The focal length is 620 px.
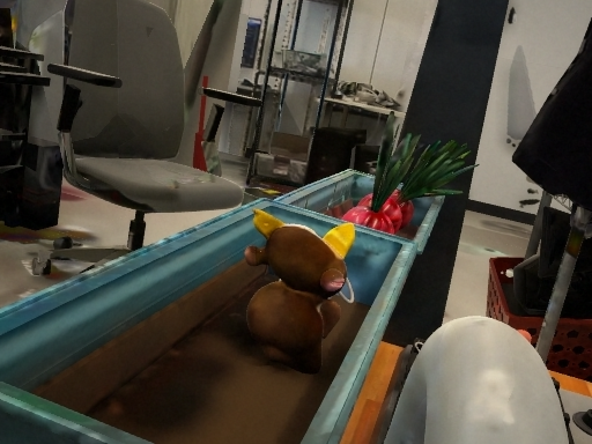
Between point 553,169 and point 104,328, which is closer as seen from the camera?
point 104,328

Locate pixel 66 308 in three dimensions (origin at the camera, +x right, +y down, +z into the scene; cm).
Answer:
(-7.2, 2.7, 19.2)

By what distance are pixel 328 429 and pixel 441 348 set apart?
6.8 centimetres

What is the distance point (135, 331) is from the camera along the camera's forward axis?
23.2cm

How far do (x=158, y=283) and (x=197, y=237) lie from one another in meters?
0.037

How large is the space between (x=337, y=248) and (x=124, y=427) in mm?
117

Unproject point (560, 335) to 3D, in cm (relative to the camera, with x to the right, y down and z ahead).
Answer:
(58.3, 25.1, 135.8)

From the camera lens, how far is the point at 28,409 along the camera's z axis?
0.442ft

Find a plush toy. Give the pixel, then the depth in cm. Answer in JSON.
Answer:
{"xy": [288, 303], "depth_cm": 26.1}

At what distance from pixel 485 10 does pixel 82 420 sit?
0.555 metres

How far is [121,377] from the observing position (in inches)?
8.85

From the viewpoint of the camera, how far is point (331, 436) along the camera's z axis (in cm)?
15.1

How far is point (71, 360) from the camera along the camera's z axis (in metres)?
0.200

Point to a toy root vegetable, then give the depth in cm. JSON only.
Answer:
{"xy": [393, 163], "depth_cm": 42.0}

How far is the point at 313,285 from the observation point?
0.262 meters

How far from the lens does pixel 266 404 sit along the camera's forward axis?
0.238 metres

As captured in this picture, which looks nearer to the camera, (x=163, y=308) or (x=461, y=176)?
(x=163, y=308)

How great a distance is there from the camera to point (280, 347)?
0.262 meters

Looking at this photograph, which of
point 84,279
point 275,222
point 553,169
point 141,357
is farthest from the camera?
point 553,169
